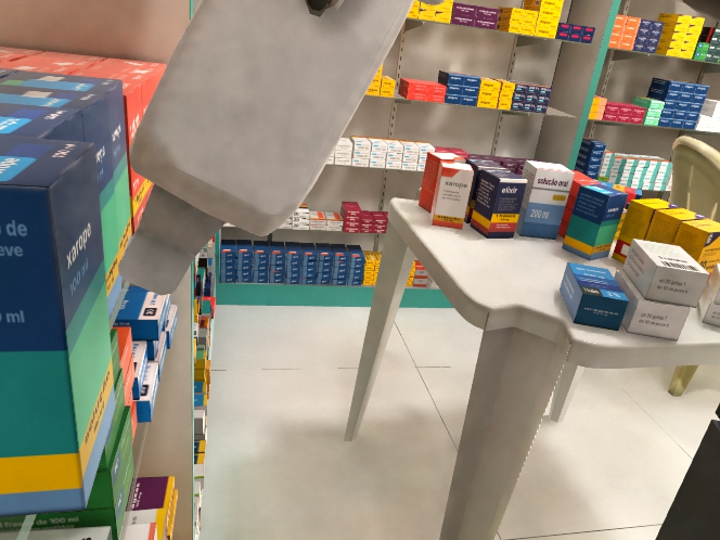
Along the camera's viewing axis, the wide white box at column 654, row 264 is 0.760 m out.
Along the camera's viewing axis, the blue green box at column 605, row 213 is 1.006 m out.
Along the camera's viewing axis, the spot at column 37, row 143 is 0.214 m out.
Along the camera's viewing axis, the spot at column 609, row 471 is 1.612 m out.
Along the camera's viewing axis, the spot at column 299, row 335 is 2.114 m out.
